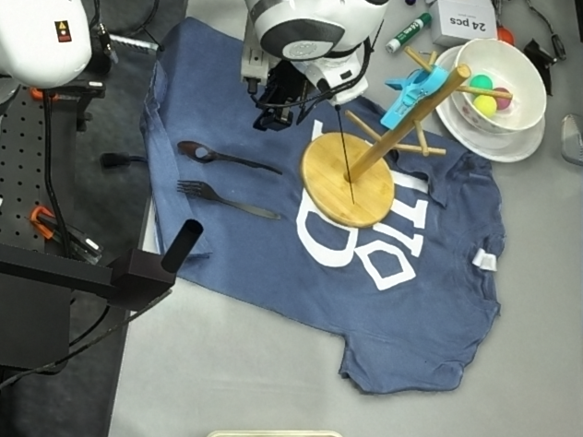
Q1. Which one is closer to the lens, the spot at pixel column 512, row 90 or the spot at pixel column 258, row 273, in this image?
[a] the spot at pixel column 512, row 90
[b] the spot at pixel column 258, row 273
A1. [b] the spot at pixel column 258, row 273

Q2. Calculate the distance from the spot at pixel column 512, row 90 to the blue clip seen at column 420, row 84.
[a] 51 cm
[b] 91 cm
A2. [a] 51 cm

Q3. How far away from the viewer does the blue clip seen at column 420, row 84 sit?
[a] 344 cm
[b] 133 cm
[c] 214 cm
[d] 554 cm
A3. [c] 214 cm

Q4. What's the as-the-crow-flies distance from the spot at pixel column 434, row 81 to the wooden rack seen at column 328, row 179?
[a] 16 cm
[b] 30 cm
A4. [b] 30 cm

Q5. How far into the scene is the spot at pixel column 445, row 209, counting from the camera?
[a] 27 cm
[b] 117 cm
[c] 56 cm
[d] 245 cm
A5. [d] 245 cm

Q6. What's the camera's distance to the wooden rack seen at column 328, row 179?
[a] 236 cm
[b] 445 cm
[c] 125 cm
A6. [a] 236 cm

